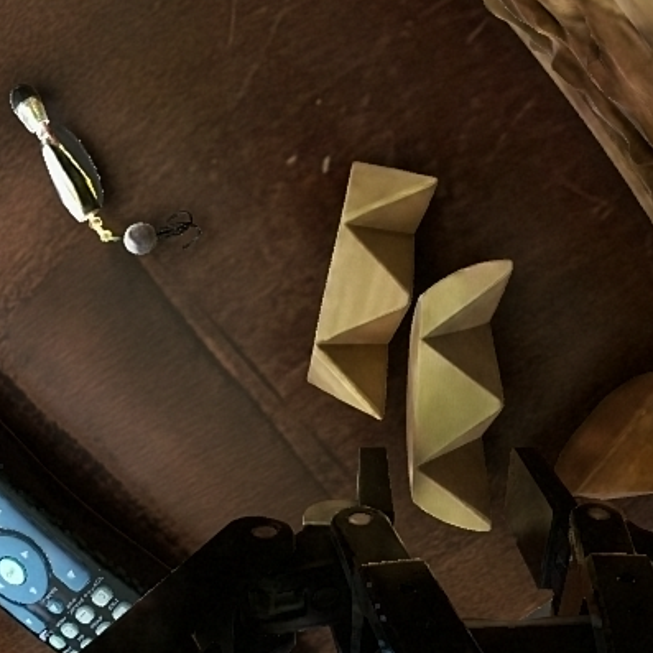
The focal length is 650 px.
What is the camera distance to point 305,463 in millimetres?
192

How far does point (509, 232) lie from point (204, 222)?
85mm

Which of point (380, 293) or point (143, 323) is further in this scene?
point (143, 323)

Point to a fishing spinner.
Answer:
(74, 176)

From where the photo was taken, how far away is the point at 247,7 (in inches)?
6.50

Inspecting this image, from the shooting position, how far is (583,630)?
0.087 metres

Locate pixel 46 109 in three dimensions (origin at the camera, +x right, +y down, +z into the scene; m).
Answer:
(-0.082, -0.066, 0.172)

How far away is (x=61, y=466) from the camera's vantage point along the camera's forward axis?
0.196m

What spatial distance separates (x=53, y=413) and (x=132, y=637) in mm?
125

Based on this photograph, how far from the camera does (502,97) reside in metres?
0.168

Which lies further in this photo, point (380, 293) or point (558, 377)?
point (558, 377)

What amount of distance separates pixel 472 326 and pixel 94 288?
0.110 meters

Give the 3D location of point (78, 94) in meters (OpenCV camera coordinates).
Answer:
(-0.072, -0.069, 0.171)

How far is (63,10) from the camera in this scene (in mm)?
166

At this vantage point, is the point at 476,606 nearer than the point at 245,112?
No

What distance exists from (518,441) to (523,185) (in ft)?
0.251

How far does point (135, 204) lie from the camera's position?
0.178 meters

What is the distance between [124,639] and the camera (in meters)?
0.083
